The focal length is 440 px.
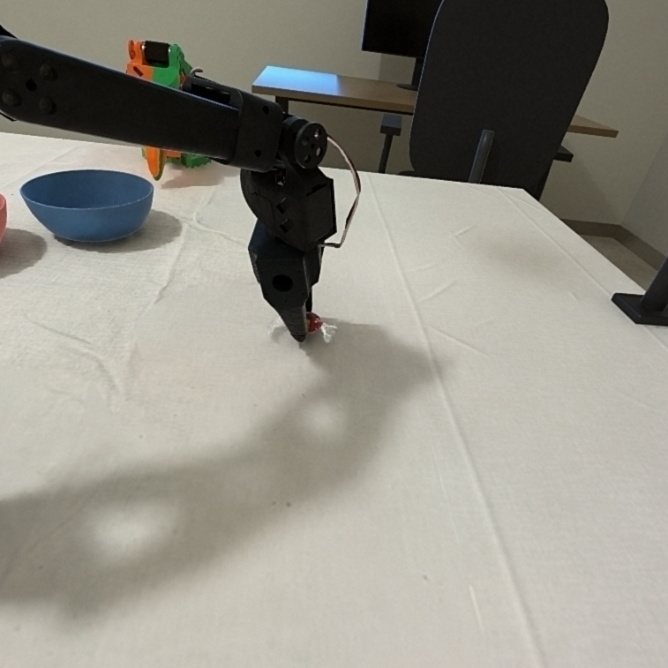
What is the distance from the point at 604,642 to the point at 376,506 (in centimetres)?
12.2

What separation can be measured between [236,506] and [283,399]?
89mm

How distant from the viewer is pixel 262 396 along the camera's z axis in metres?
0.32

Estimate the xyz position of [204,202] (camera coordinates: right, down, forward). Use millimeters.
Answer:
(-177, -179, 603)

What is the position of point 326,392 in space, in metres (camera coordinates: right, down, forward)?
(-0.005, 0.043, 0.328)

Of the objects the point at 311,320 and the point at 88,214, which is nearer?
the point at 311,320

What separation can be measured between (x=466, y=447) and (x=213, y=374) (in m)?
0.19

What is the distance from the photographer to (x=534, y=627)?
21.2 centimetres

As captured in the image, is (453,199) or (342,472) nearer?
(342,472)

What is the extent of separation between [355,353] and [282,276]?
0.10 metres

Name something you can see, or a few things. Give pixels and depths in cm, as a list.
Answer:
- wrapped candy (313,324): 36.8 cm
- blue bowl (86,207): 52.5 cm

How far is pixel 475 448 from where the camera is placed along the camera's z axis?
0.30 meters

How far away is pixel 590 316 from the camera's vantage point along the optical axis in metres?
0.47

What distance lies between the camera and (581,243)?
2.110 feet

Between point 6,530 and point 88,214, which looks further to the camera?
point 88,214

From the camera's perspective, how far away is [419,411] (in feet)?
1.06

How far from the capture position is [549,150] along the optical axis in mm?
1374

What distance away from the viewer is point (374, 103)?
1.74m
